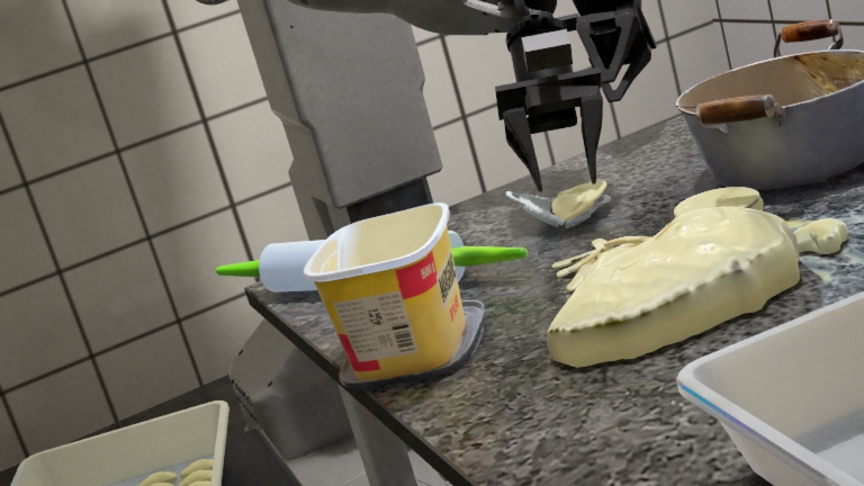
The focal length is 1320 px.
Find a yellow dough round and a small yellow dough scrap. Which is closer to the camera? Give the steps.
Yellow dough round: pixel (568, 199), depth: about 126.1 cm
Small yellow dough scrap: pixel (809, 237), depth: about 102.7 cm
Compare the depths: 102.7 < 126.1
Answer: small yellow dough scrap
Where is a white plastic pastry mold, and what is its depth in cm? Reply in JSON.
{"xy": [536, 208], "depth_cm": 123.9}
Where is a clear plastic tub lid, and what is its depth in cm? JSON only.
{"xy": [473, 308], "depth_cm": 110.4}
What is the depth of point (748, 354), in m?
0.75
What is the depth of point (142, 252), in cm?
299.2
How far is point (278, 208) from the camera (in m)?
3.11
